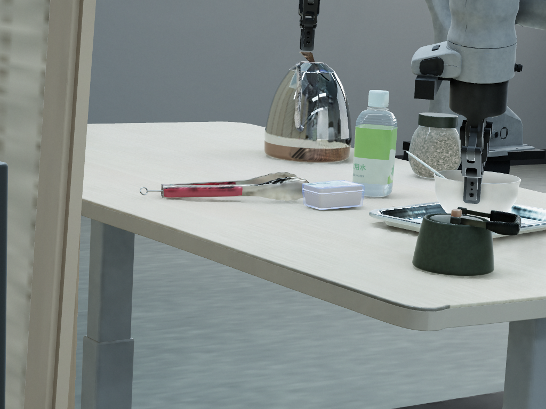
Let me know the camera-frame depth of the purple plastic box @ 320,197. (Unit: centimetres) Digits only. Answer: 218
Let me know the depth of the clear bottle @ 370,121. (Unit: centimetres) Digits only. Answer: 231
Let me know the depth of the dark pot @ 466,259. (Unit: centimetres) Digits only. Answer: 178
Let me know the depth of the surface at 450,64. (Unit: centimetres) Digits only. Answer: 197
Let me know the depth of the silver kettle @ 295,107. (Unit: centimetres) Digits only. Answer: 260
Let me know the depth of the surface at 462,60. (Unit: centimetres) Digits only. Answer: 196
